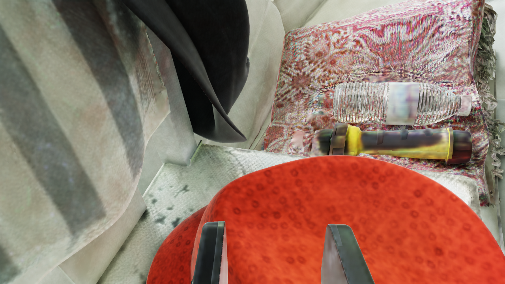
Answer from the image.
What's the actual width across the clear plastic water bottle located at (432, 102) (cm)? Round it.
Approx. 6 cm
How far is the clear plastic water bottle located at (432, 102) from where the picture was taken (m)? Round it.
Approx. 0.51 m
